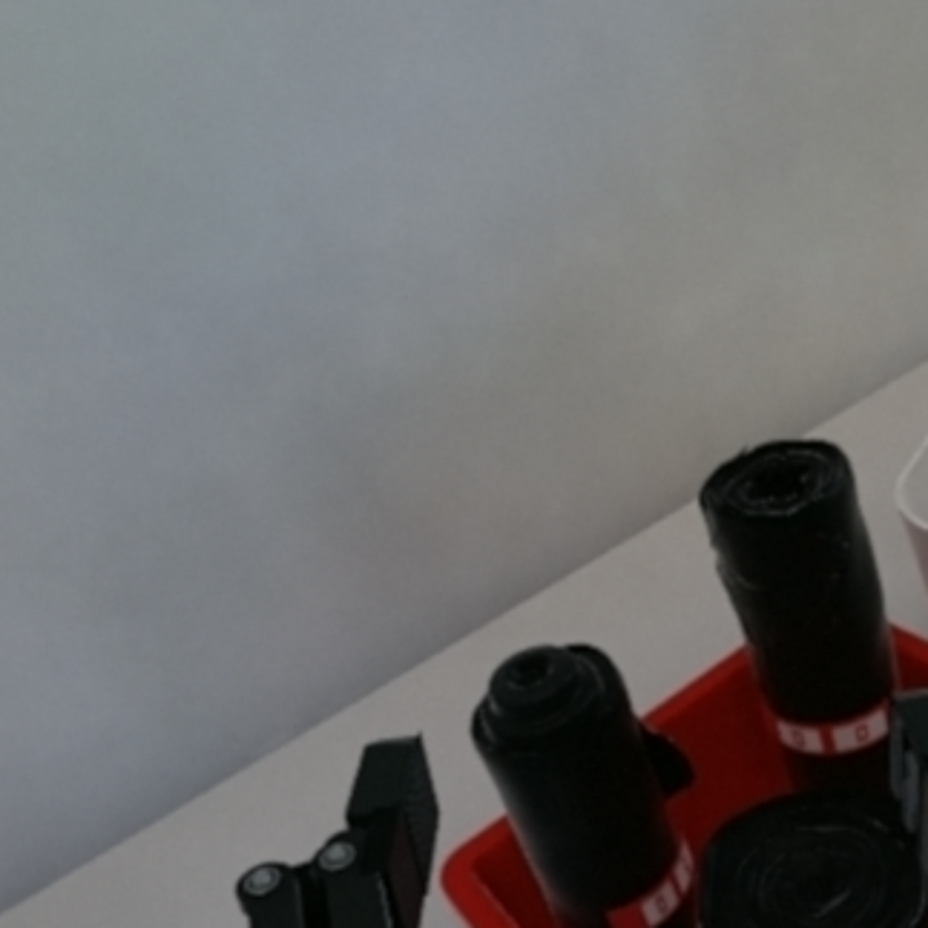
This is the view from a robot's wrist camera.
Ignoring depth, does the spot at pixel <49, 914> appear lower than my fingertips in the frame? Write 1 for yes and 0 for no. 1
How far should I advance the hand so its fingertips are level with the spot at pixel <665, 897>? 78 mm
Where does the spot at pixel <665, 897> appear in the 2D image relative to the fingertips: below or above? below
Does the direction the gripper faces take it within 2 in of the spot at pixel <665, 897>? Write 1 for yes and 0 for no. 0
